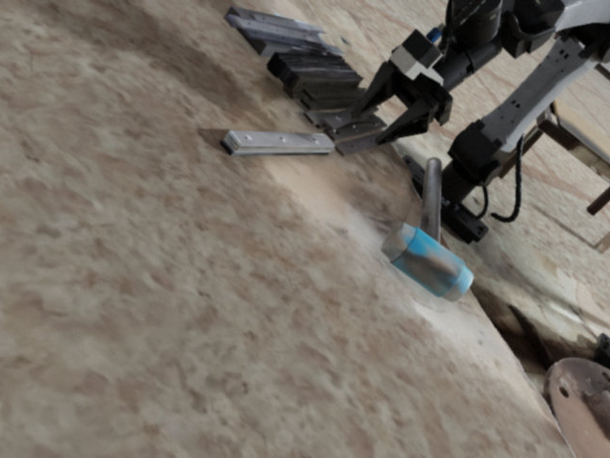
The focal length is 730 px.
the hammer at (404, 253) camera range ... 80.6 cm
estimated depth of the dark metal bar at (347, 83) ... 112.7 cm
range the hammer at (404, 253) to the dark metal bar at (347, 83) ... 41.0 cm
the spot at pixel (247, 262) camera distance ... 67.7 cm
d(the silver perforated strip at (239, 135), the small low table at (590, 148)) ... 104.1 cm
the silver perforated strip at (239, 135) camera distance ... 80.5 cm
estimated depth of the small low table at (590, 148) ... 158.4 cm
